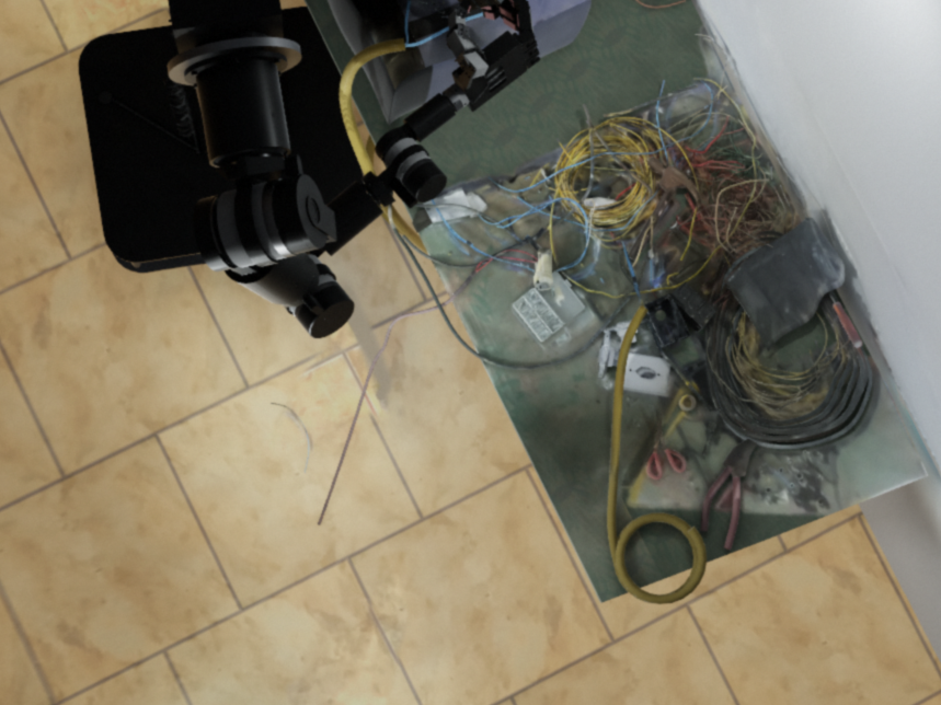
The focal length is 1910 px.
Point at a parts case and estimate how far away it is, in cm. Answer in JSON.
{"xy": [536, 315], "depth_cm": 402.9}
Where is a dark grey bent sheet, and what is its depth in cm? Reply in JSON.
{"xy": [798, 267], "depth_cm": 400.9}
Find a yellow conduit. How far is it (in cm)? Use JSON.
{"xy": [623, 577], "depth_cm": 392.1}
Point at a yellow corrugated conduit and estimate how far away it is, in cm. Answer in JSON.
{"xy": [344, 104], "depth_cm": 379.0}
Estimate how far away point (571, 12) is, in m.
3.799
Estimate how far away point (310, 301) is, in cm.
332.6
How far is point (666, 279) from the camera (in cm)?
406.3
